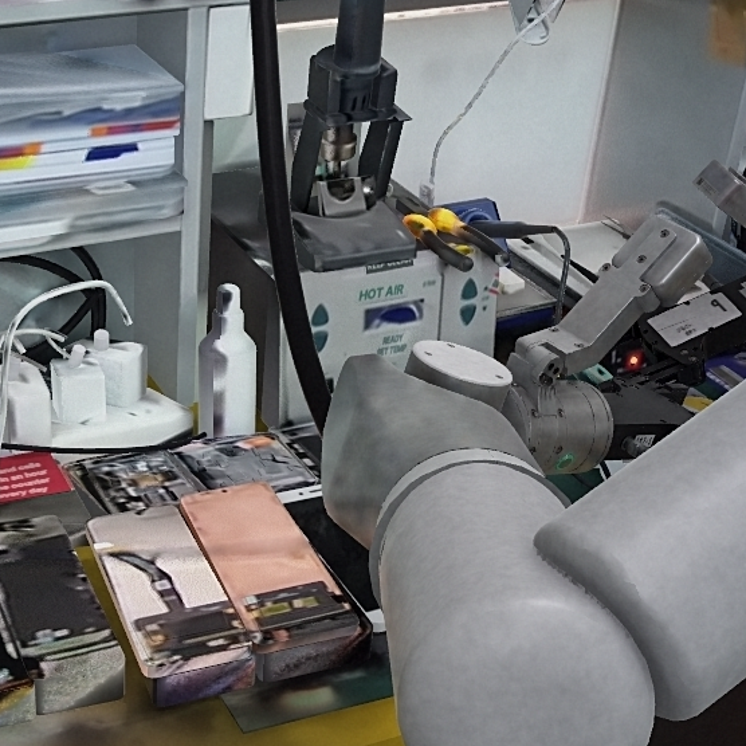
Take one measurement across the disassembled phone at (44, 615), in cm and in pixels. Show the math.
Real size ~ 6.3 cm
Endpoints: (9, 629), (96, 595)
Size in pixels = sqrt((96 - 9)**2 + (629 - 595)**2) = 93 px
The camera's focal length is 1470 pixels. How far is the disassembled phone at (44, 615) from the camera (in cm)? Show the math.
Distance from the camera = focal length * real size / size in pixels = 1470 * 6.3 / 93 = 99.6 cm
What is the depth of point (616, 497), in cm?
51.7
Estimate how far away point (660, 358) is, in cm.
116.0
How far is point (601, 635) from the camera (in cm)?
48.9
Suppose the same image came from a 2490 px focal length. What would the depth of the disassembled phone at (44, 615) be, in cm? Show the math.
Distance from the camera = focal length * real size / size in pixels = 2490 * 6.3 / 93 = 168.7 cm
